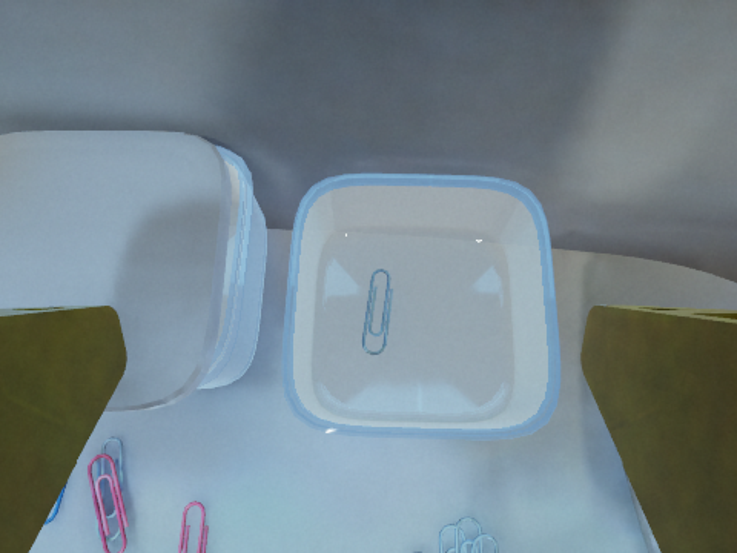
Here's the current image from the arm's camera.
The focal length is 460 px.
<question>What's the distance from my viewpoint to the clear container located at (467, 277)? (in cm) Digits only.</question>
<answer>16.9</answer>
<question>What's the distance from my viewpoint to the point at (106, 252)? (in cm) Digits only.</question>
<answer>12.8</answer>
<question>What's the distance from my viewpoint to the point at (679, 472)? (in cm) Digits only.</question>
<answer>6.6</answer>
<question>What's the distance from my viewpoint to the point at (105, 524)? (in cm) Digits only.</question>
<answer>14.6</answer>
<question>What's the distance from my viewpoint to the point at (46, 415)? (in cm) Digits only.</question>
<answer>7.6</answer>
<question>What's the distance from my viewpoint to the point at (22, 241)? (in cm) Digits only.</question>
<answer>12.9</answer>
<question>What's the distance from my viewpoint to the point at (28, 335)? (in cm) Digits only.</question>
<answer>7.2</answer>
